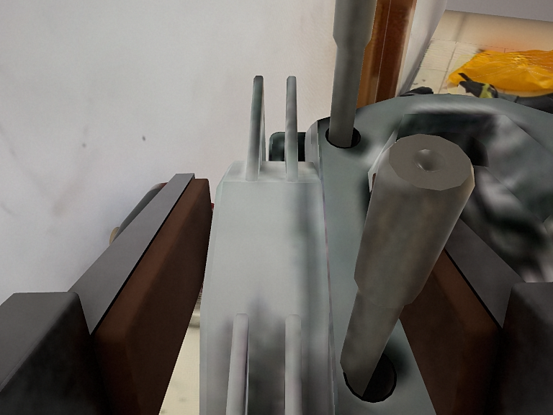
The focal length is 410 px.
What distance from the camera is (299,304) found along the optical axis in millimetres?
69

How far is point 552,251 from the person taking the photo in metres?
0.094

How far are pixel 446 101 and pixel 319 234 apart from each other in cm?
5.1

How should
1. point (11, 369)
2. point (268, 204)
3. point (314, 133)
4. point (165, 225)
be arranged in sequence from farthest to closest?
point (314, 133) > point (268, 204) > point (165, 225) > point (11, 369)

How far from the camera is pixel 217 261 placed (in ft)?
0.244

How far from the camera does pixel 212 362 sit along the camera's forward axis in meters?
0.069

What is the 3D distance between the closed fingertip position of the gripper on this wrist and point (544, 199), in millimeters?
61

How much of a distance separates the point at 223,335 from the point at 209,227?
21 mm

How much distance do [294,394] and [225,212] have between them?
0.036 meters

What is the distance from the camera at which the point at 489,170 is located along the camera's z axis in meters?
0.108

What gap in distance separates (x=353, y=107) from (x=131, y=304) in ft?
0.199

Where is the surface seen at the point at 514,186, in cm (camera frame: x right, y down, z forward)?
(6.0, -0.5, 10.3)

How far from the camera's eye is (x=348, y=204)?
8.2 cm

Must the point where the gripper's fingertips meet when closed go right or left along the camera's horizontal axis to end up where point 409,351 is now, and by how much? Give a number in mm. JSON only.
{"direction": "right", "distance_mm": 18}

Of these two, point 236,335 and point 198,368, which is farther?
point 198,368

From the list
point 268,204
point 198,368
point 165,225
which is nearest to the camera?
point 165,225

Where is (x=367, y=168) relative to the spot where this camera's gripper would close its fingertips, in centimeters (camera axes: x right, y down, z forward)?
(1.7, -0.9, 0.4)

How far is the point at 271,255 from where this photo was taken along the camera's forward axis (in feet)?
0.247

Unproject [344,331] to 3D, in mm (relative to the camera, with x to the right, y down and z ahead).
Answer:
(11, 20, 67)

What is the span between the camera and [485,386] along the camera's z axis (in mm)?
40

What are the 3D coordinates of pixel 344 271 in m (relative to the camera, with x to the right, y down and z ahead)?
(0.012, 0.011, 0.073)

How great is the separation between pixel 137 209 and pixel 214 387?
30.3 centimetres

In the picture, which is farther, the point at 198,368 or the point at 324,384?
the point at 198,368

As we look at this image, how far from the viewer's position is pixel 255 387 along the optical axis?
70 millimetres

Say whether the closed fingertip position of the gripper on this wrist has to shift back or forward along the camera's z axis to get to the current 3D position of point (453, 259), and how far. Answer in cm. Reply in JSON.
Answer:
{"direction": "back", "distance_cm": 3.5}

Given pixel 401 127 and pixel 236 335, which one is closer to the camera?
pixel 236 335
